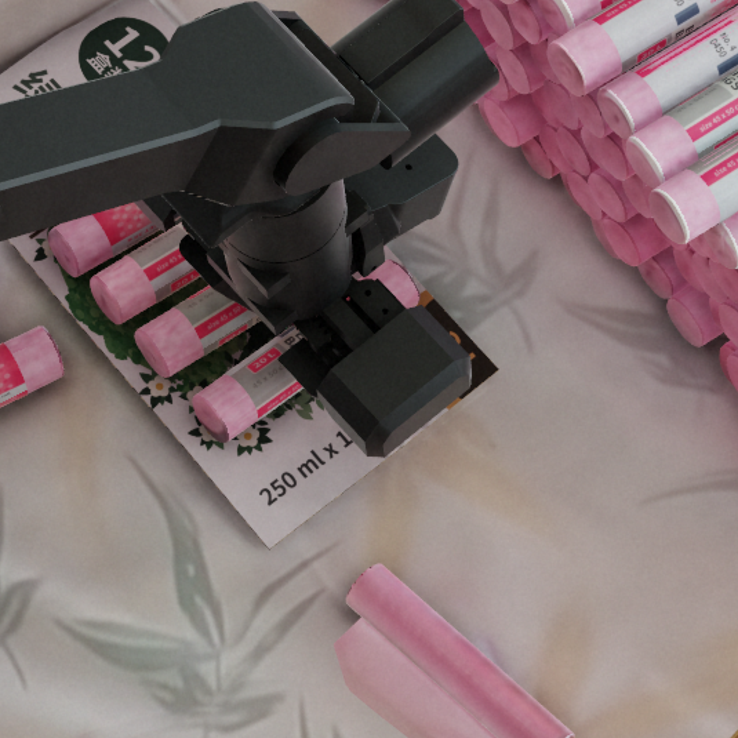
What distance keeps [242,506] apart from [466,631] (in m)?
0.122

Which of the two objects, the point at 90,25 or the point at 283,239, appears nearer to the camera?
the point at 283,239

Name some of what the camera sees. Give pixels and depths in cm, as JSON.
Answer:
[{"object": "stacked roll", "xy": [621, 48], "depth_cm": 148.0}]

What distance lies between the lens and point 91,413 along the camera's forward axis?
1.566 meters

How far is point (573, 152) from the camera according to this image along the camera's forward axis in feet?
5.154

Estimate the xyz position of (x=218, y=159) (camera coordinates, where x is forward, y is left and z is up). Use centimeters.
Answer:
(127.9, 5.9, 8.2)

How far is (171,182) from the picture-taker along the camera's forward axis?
1.274 metres

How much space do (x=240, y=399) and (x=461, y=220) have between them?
0.163 meters

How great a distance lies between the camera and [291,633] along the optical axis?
59.74 inches

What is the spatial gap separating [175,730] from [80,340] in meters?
0.207

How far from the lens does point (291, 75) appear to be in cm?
129.4

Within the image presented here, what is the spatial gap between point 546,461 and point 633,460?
4.2 centimetres

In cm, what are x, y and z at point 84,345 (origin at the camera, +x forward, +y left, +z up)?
(158.2, 13.8, 1.1)

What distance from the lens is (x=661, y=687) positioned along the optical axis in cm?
151.2

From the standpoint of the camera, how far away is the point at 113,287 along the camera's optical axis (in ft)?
5.091

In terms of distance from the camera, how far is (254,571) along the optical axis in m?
1.531

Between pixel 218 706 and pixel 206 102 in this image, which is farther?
pixel 218 706

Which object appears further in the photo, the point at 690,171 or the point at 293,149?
the point at 690,171
